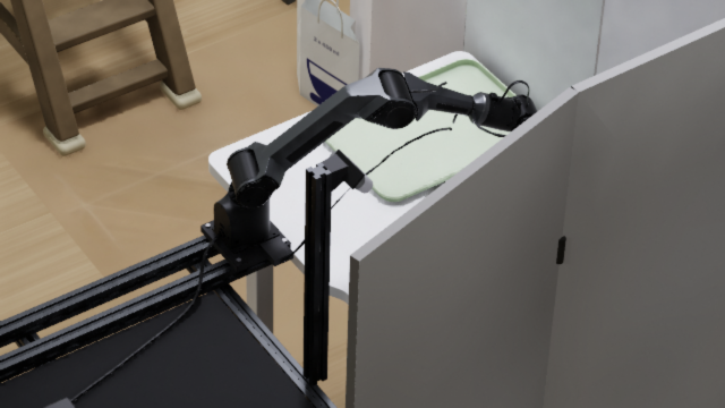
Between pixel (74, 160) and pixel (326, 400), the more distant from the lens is pixel (74, 160).
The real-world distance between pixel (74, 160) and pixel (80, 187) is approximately 0.10 meters.
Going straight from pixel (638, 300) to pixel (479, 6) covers 1.47 meters.
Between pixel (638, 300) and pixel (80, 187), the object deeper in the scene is pixel (80, 187).
